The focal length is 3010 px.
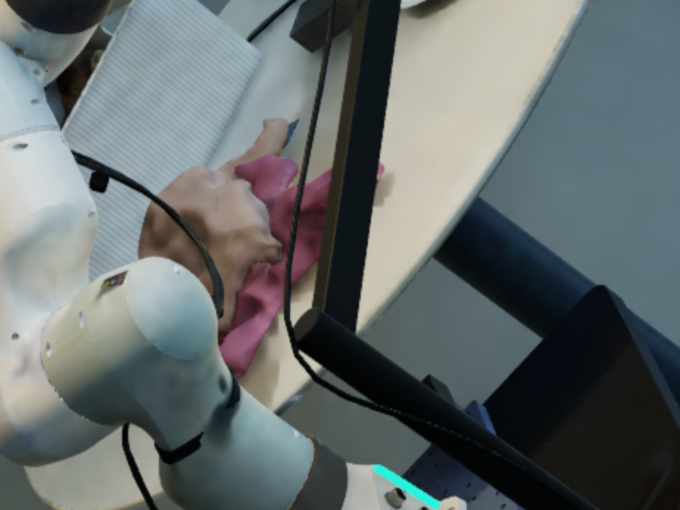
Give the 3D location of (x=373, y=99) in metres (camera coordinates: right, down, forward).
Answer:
(0.025, -0.116, 2.240)

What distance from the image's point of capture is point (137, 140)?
306.9 cm

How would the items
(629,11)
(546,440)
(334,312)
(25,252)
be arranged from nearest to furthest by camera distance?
(334,312) < (25,252) < (546,440) < (629,11)

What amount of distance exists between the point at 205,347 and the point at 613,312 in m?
0.44

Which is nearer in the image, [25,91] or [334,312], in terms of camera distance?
[334,312]

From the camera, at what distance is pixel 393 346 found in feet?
12.76

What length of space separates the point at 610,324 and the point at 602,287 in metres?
0.06

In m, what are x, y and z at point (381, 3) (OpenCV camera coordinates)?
(0.032, -0.191, 2.289)

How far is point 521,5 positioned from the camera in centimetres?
268.6

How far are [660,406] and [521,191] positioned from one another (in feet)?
4.26

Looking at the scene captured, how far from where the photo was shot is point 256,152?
9.546ft

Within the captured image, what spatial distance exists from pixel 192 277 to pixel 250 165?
0.45 m

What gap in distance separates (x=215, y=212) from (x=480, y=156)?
11.46 inches

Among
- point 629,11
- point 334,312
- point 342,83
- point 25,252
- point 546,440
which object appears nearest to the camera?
point 334,312

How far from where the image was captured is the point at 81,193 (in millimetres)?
2491

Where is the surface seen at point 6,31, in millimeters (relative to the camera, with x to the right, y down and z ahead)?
(-281, -189, 2536)

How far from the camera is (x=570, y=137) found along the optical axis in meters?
3.77

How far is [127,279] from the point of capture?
2400mm

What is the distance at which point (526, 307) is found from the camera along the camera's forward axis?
3.05 meters

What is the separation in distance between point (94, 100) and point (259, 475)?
67.8 cm

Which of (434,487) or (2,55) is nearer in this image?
(2,55)

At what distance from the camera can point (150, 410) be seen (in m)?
2.43
